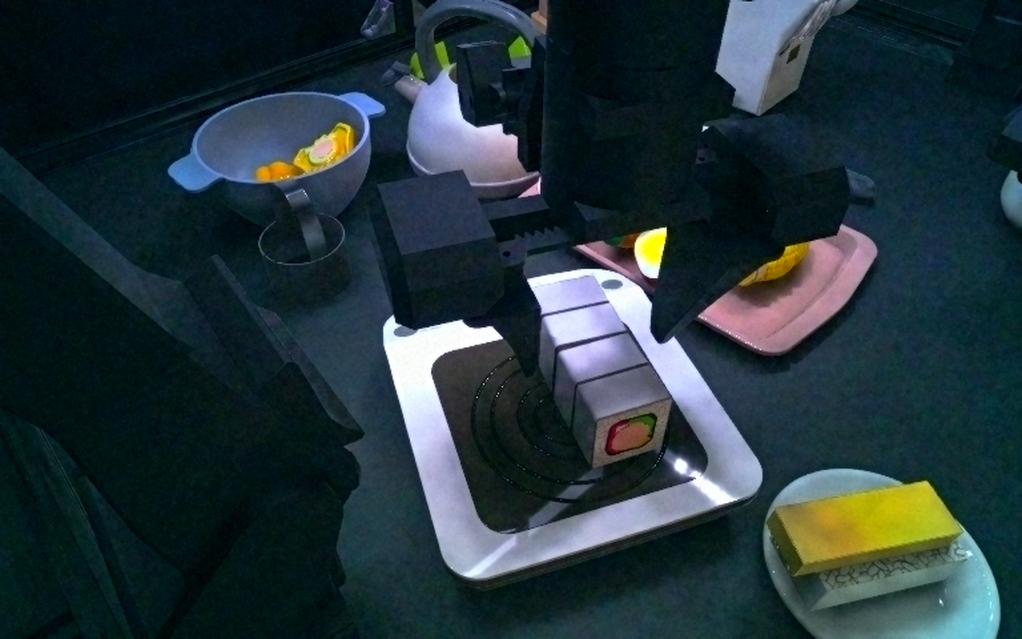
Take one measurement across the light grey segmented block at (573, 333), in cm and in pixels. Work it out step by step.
Physical size ≈ 4.8 cm
Endpoints: (538, 363), (610, 303)
Size in the image = √((610 − 538)² + (363 − 303)²) = 94 px
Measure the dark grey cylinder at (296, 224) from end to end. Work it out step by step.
Physical size ≈ 8.0 cm
Endpoints: (281, 179), (322, 302)
Size in the image = √((322 − 281)² + (302 − 179)²) = 130 px
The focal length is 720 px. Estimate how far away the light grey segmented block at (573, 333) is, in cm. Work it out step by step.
Distance from the camera = focal length × physical size / size in the image = 720 × 4.8 / 94 = 36.8 cm
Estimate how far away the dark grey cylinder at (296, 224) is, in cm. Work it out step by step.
Distance from the camera = focal length × physical size / size in the image = 720 × 8.0 / 130 = 44.3 cm
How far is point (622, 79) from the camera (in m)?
0.217
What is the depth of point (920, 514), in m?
0.308
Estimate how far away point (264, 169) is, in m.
0.531
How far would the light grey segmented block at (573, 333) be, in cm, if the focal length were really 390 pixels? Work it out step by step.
Distance from the camera = focal length × physical size / size in the image = 390 × 4.8 / 94 = 19.9 cm
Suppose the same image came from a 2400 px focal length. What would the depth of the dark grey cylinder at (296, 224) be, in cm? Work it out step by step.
Distance from the camera = focal length × physical size / size in the image = 2400 × 8.0 / 130 = 147.7 cm
